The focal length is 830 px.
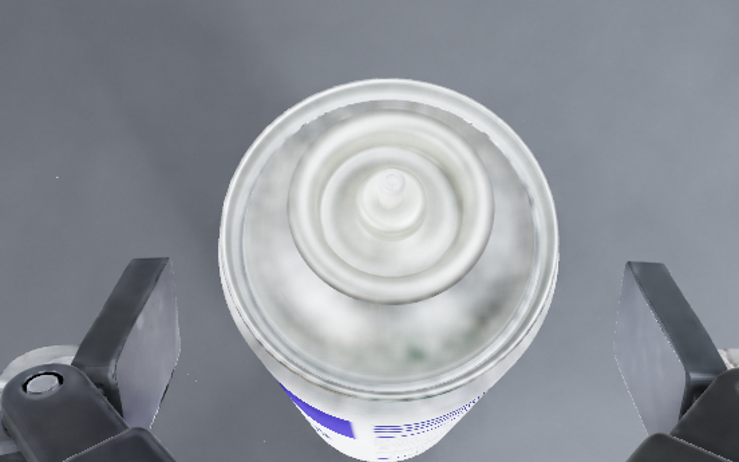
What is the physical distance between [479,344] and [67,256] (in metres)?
0.223

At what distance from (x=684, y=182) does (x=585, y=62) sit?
0.208ft

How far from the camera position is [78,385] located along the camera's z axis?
11.6 cm

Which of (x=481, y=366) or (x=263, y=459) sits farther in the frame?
(x=263, y=459)

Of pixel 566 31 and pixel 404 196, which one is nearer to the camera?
pixel 404 196

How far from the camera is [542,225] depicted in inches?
5.66

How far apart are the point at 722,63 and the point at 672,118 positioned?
34 millimetres

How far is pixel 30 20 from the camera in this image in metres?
0.346

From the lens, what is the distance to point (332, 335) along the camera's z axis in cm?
12.9

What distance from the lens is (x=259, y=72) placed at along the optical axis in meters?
0.338

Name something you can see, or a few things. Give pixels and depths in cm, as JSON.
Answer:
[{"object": "spray can", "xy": [425, 225], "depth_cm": 12.9}]

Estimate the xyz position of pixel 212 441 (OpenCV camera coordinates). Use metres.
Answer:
(-0.055, 0.074, 0.292)

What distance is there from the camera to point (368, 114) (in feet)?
0.430

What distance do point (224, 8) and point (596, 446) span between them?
227 millimetres

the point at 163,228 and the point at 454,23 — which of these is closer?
the point at 163,228

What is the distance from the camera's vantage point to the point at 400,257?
5.08 inches

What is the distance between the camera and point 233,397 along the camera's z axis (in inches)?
11.69

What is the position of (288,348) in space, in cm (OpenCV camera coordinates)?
(-1.3, 2.0, 13.8)
